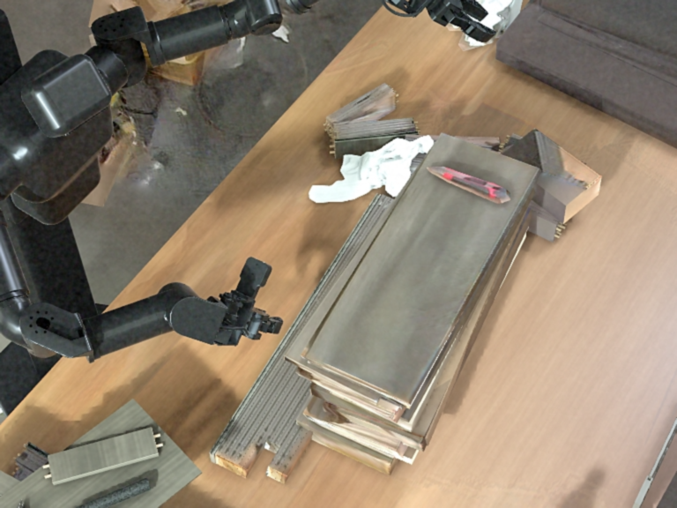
spatial distance the short grey plank at pixel (x=123, y=446) to the white cloth at pixel (x=398, y=158):
3.3ft
the long grey strip at pixel (x=368, y=213) range from camera:
9.4ft
distance from camera to the white cloth at pixel (x=398, y=158):
9.6ft
